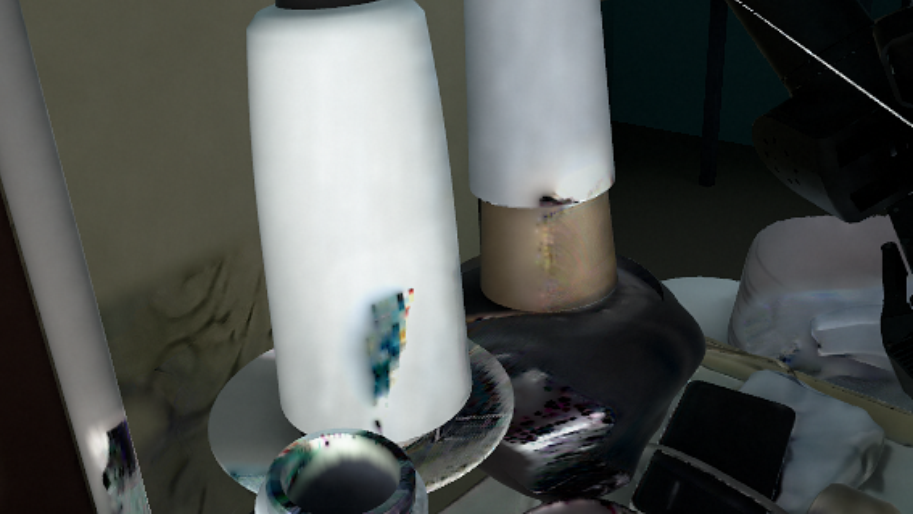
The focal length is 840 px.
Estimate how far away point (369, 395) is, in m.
0.296
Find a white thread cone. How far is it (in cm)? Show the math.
Position in the image: (338, 303)
Opposite edges: (259, 225), (453, 204)
Span in pixels = √((453 - 259)² + (225 - 204)²) = 195 px
Real span ≈ 6.9 cm
Depth = focal length × real span / span in pixels = 840 × 6.9 / 195 = 29.7 cm
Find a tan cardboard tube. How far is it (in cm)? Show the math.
Position in the image: (567, 255)
Opposite edges: (481, 258), (615, 248)
Span in pixels = √((615 - 481)² + (258 - 248)²) = 134 px
Real span ≈ 6.5 cm
Depth = focal length × real span / span in pixels = 840 × 6.5 / 134 = 40.7 cm
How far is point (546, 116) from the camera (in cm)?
36.8
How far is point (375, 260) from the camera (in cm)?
27.8
